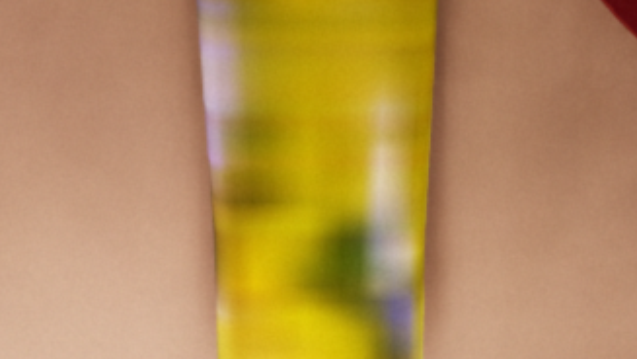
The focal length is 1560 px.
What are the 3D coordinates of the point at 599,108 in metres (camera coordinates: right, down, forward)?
(0.030, -0.008, 0.168)

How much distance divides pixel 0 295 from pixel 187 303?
0.022m

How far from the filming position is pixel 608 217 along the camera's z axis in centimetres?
17.6

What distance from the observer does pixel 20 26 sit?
0.163 meters

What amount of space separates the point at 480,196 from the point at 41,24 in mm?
52

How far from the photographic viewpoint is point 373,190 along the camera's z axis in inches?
6.49

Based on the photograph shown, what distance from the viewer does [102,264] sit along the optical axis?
0.182m

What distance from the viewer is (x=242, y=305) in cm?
17.2

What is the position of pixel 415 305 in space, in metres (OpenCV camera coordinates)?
(0.011, 0.014, 0.172)

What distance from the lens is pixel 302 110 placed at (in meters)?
0.160

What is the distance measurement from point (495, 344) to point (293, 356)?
0.027 metres

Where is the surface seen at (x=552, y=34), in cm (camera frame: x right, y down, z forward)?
(2.4, -1.5, 16.3)

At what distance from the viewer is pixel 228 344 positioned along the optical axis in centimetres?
17.5

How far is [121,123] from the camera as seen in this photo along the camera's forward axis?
6.70 inches

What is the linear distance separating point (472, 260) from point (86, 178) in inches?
1.77

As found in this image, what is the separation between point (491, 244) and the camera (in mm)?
179
